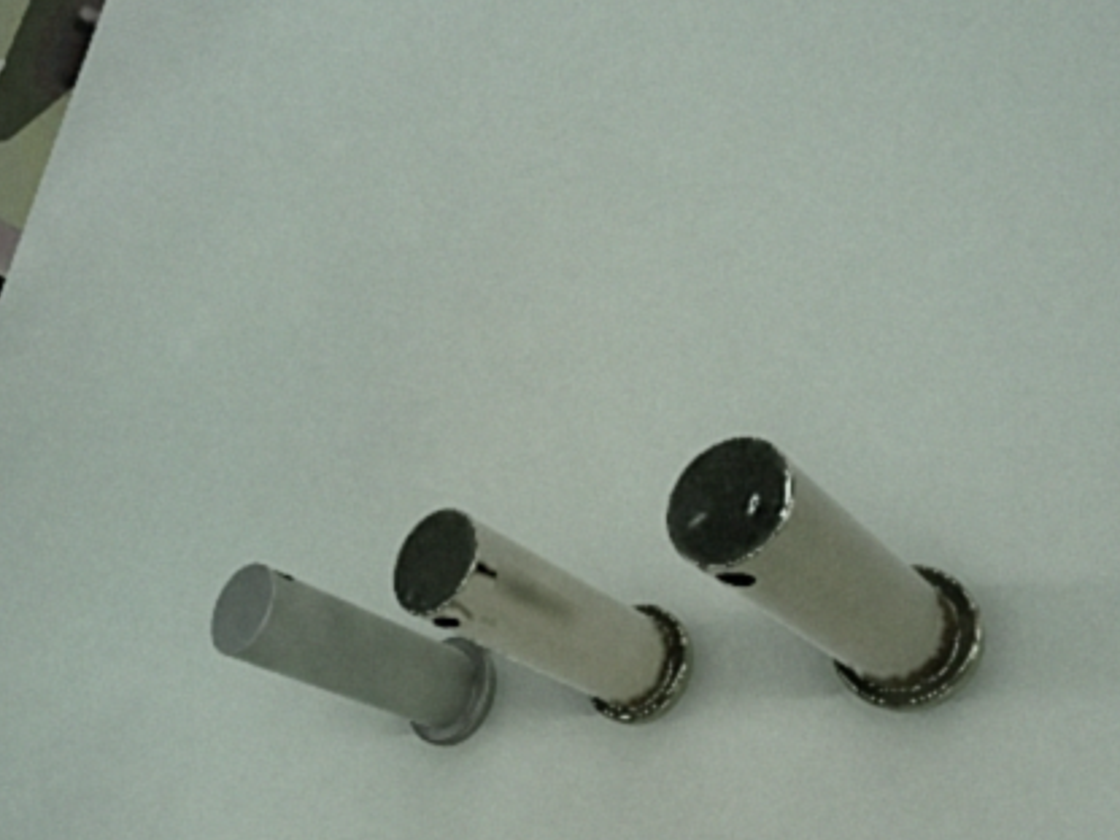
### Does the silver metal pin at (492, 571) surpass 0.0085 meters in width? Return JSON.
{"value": true}

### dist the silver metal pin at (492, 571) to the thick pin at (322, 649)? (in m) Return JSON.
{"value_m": 0.055}

